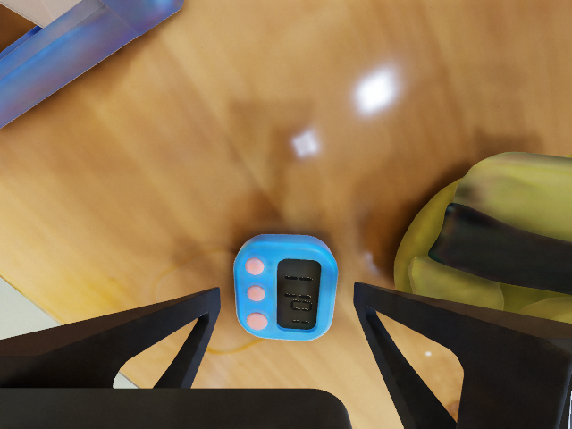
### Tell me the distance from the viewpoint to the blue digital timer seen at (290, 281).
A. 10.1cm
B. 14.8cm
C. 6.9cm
A

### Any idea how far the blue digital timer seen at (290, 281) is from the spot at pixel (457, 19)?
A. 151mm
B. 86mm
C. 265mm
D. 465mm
A

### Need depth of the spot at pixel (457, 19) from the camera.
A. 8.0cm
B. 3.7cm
A

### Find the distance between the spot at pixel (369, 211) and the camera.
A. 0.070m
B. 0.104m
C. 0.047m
B

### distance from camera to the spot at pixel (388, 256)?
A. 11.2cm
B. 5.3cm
A

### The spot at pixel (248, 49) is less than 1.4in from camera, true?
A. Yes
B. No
B

